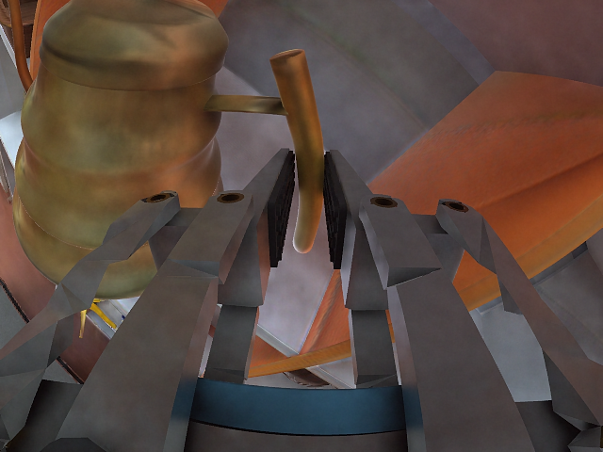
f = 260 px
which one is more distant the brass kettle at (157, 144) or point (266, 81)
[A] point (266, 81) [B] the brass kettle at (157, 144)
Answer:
A
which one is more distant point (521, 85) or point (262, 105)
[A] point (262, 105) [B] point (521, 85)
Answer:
B
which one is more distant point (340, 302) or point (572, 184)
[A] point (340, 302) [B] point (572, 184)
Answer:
A
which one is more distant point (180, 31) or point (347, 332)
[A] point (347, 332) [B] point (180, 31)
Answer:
A
